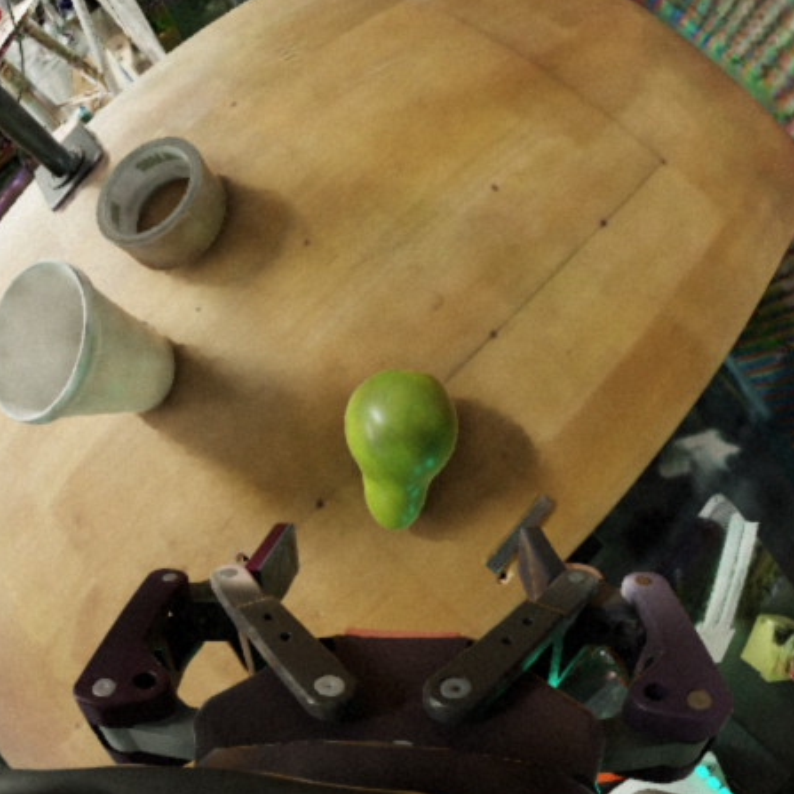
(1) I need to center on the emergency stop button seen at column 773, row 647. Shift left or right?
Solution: right
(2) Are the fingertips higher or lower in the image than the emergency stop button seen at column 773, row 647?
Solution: higher
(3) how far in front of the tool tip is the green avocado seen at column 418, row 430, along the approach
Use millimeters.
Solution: 53 mm
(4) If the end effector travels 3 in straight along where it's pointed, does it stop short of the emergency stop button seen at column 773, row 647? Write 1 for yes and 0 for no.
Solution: 1
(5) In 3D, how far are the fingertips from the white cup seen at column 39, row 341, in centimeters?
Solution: 25 cm
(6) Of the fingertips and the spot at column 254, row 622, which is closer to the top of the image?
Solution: the fingertips
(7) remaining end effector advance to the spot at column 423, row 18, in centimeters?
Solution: 22 cm
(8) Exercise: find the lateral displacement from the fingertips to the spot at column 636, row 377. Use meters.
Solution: 0.16 m to the right
